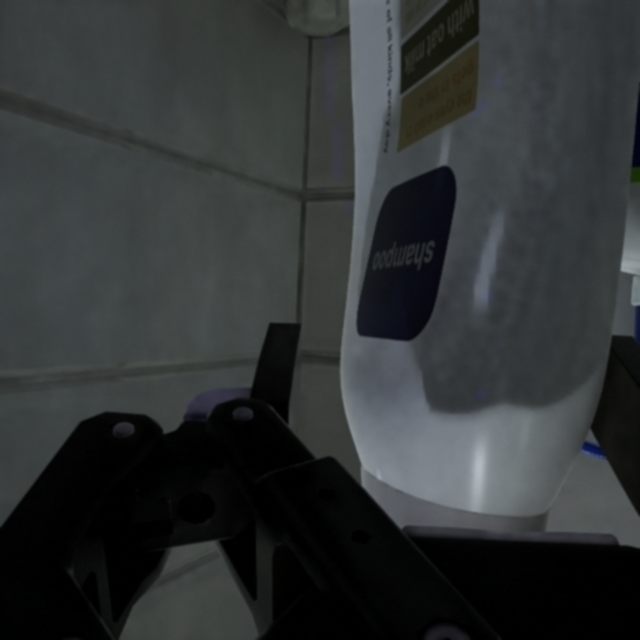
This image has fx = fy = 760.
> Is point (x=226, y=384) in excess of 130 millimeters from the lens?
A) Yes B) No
A
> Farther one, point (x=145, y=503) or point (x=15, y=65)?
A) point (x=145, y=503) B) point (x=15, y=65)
B
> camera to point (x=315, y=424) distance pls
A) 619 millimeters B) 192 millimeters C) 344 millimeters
C
